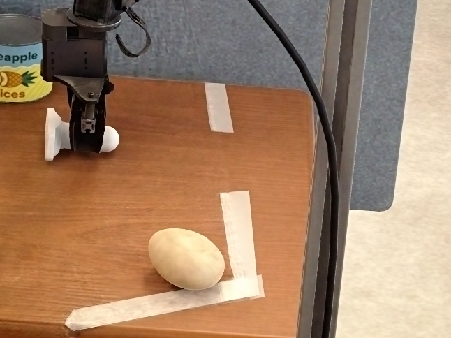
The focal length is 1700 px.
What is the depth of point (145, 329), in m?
1.08
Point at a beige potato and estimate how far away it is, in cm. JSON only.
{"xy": [176, 263], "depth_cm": 110.5}
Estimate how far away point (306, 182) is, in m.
1.27
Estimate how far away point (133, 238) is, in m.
1.18
